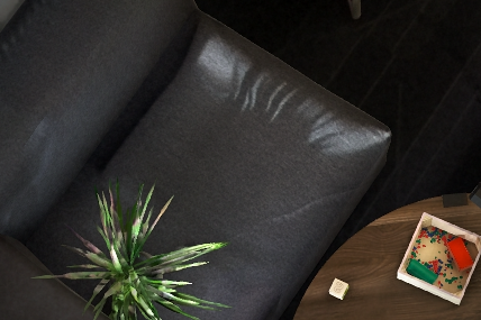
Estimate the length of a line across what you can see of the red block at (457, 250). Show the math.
Physical span ≈ 6.4 cm
Endpoints: (452, 240), (467, 269)
Apparent span = √((467 - 452)² + (269 - 240)²) = 33 px
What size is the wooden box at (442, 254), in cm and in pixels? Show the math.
Physical span ≈ 13.8 cm
Endpoints: (427, 290), (455, 225)
Apparent span = √((455 - 427)² + (290 - 225)²) = 71 px
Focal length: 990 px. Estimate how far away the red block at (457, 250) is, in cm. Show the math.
Distance from the camera = focal length · physical span / apparent span = 990 · 6.4 / 33 = 192.0 cm
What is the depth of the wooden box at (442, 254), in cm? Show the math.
Distance from the camera = focal length · physical span / apparent span = 990 · 13.8 / 71 = 192.4 cm
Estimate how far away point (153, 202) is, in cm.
272.2
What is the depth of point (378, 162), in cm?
282.7
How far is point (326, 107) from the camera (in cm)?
280.2
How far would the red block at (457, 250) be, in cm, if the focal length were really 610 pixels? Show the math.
Distance from the camera = focal length · physical span / apparent span = 610 · 6.4 / 33 = 118.3 cm
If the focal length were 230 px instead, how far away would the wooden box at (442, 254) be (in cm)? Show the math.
Distance from the camera = focal length · physical span / apparent span = 230 · 13.8 / 71 = 44.7 cm
